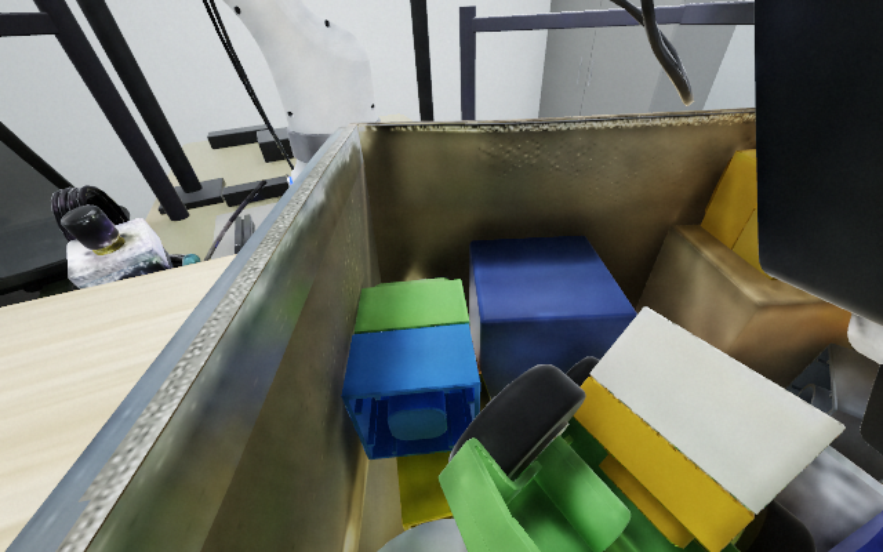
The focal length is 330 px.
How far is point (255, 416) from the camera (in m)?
0.044
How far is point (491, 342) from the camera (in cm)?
11.4
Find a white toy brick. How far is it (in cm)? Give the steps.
Pixel: (719, 472)
Opposite edges: (633, 503), (746, 365)
Size in the image = √((746 − 633)² + (503 − 365)²) = 178 px
True size ≈ 3.3 cm
Depth = focal length × true size / size in the image = 330 × 3.3 / 178 = 6.1 cm
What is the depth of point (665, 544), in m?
0.062
